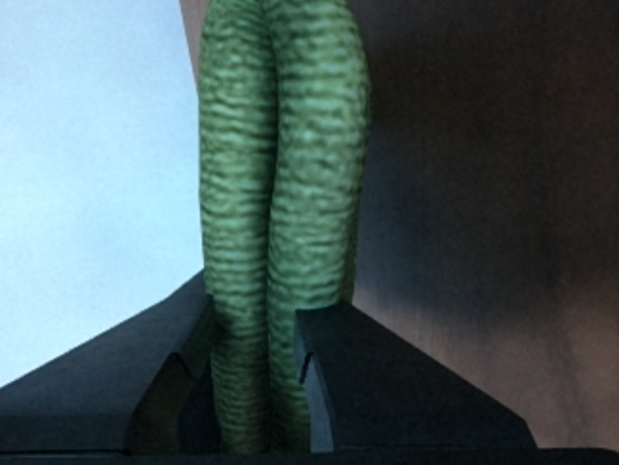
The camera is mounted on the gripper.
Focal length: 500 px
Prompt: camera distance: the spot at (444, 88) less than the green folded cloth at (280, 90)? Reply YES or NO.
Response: NO.

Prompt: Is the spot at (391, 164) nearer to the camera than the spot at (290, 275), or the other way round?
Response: The spot at (290, 275).

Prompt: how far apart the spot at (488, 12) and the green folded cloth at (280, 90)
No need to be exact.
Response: 0.08 m.

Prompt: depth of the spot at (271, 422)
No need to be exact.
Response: 0.10 m.

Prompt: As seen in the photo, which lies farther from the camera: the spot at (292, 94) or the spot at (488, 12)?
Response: The spot at (488, 12).

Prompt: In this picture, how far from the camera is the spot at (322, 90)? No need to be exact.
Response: 0.07 m.

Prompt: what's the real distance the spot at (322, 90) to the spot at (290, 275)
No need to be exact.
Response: 0.03 m.

